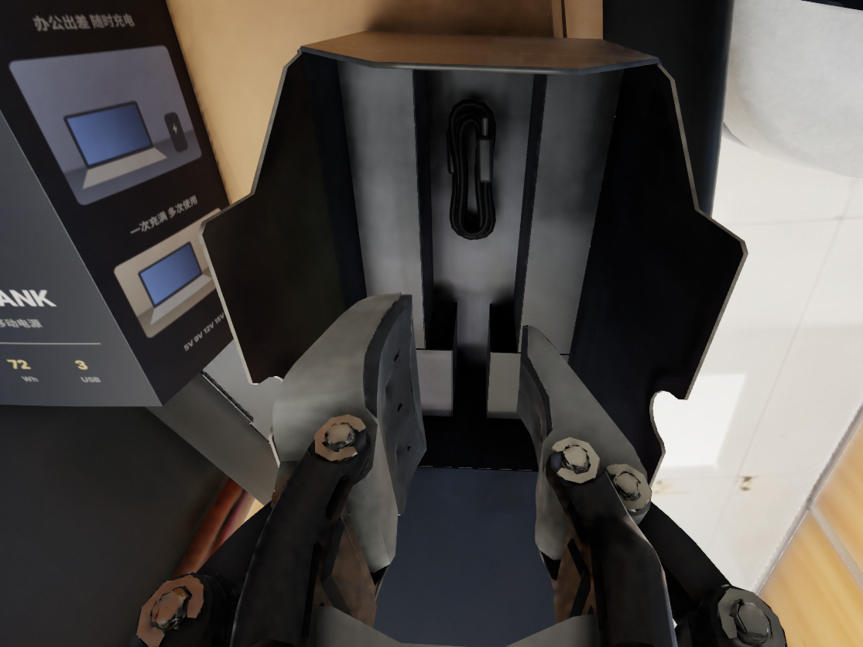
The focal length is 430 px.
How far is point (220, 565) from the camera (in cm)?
7.6
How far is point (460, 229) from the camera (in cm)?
19.9
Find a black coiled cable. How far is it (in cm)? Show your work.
Position in the image: (454, 145)
Edge pixels: (470, 99), (470, 239)
Span in the image = 239 - 99 = 140 px
True span ≈ 6.1 cm
Distance = focal length × true span / span in the image = 430 × 6.1 / 140 = 18.7 cm
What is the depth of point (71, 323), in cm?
16.0
